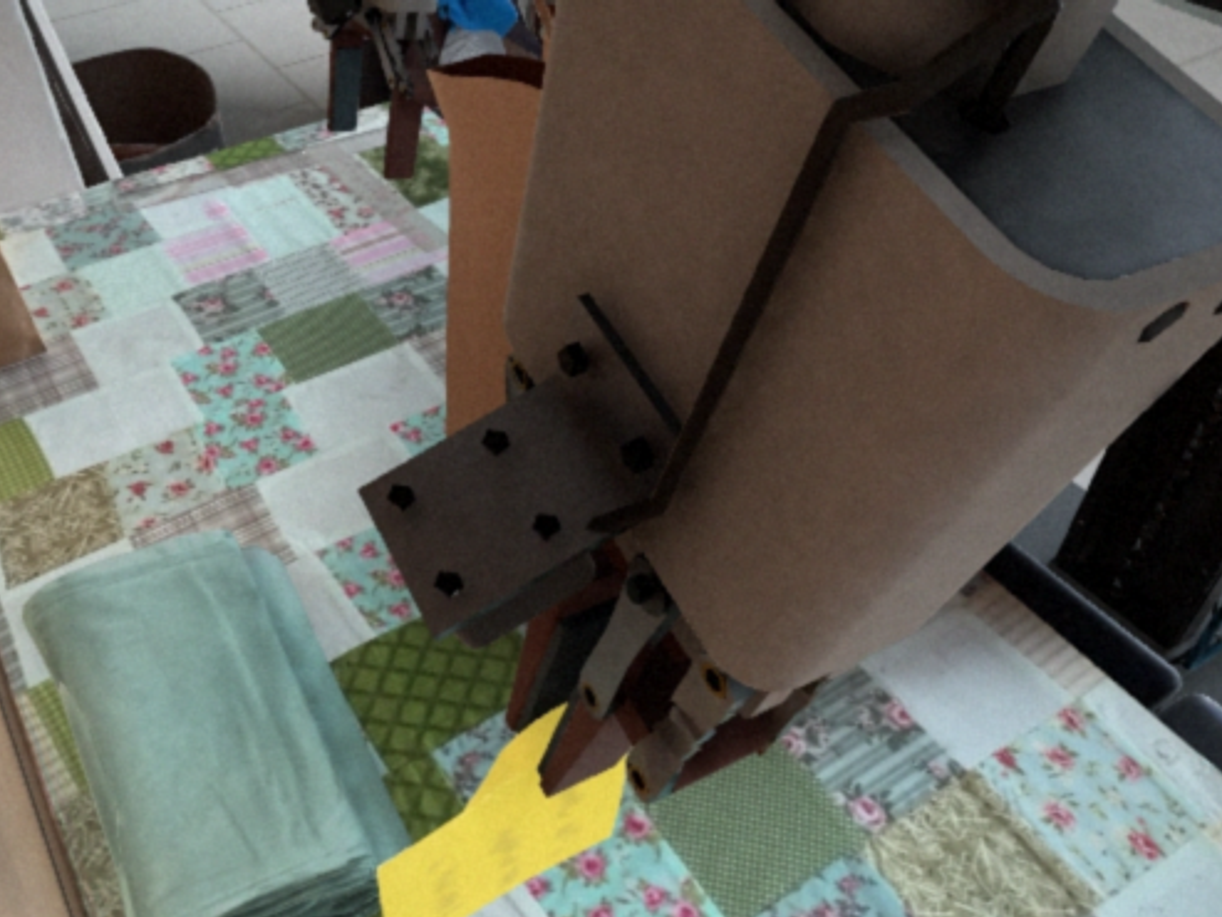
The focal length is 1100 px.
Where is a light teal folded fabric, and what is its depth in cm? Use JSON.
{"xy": [251, 702], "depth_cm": 55.9}
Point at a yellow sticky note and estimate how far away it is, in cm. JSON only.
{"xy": [444, 863], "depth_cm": 28.5}
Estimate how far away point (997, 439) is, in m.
0.107
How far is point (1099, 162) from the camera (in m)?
0.104
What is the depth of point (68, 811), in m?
0.592
